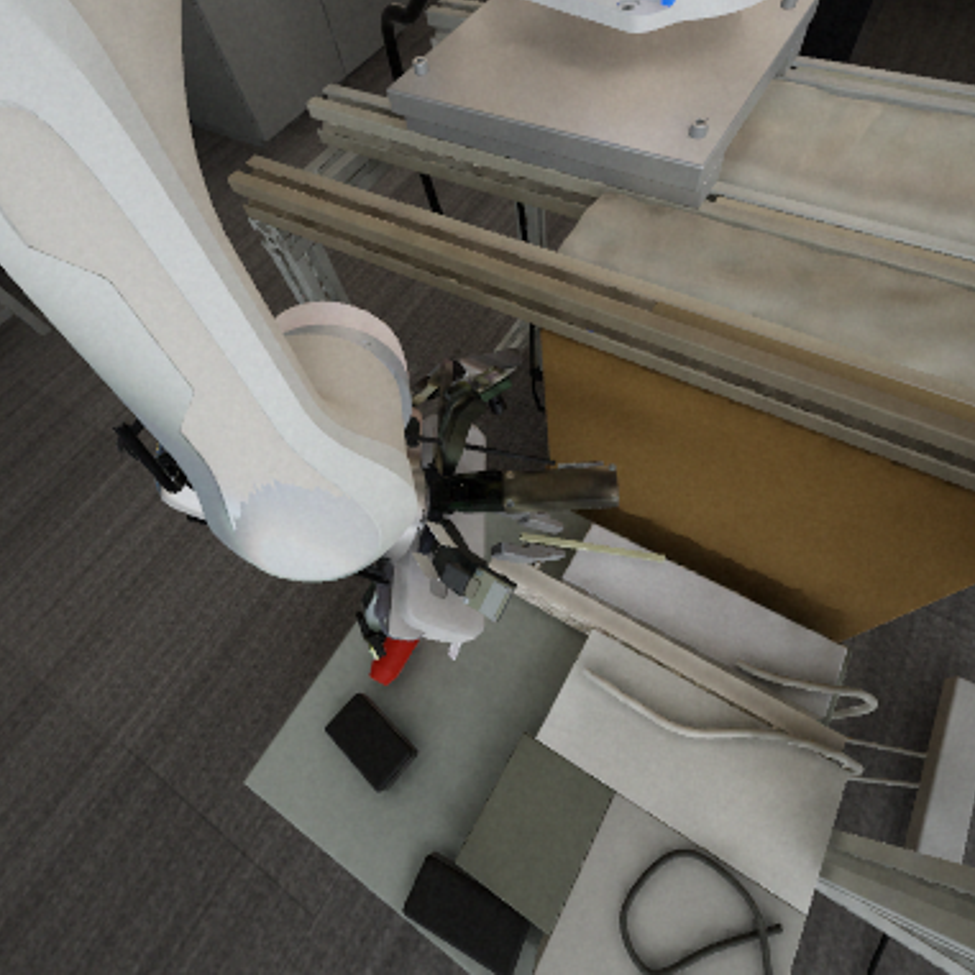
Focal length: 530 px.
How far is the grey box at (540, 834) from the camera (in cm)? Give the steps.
True size ~ 9.4 cm
Edge pixels: (484, 805), (583, 857)
Apparent size = sqrt((583 - 484)**2 + (857 - 805)**2) = 112 px
Distance = focal length * true size / apparent size = 530 * 9.4 / 112 = 44.5 cm
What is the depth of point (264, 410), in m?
0.208
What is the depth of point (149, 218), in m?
0.161
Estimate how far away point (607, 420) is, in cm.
49.5
